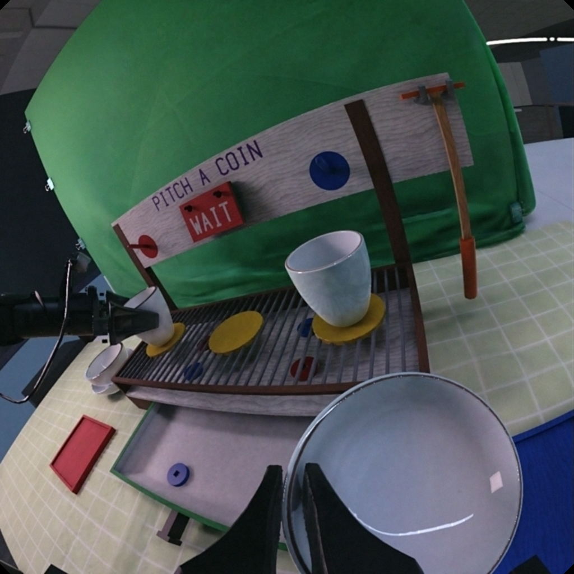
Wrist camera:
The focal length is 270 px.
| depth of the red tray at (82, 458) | 30.4 cm |
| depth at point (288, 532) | 7.5 cm |
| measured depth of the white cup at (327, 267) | 20.5 cm |
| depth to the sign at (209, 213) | 32.5 cm |
